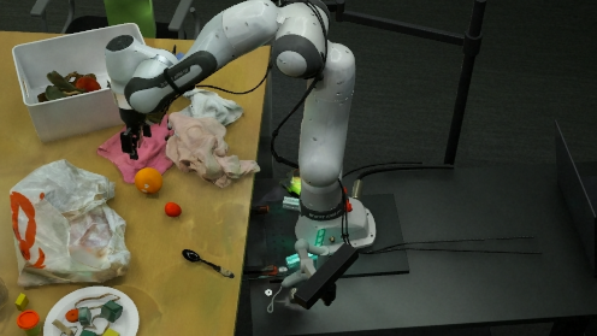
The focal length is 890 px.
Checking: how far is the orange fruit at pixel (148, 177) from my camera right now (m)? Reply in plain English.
Maybe 2.43 meters.
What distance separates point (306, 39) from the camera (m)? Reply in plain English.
I'd estimate 1.93 meters.
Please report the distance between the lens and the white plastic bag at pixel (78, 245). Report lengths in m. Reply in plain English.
Estimated at 2.35 meters.
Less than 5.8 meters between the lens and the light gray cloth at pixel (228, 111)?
Yes
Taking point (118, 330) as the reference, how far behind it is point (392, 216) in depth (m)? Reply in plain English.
Point (392, 216) is farther by 0.35 meters.
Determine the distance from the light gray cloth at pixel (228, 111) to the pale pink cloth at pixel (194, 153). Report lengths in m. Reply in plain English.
I get 0.23 meters.
